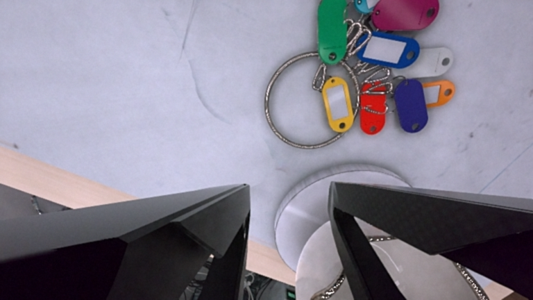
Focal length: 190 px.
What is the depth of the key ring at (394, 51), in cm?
15.7
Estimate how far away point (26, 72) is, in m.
0.166
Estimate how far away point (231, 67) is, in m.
0.162
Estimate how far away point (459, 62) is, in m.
0.158
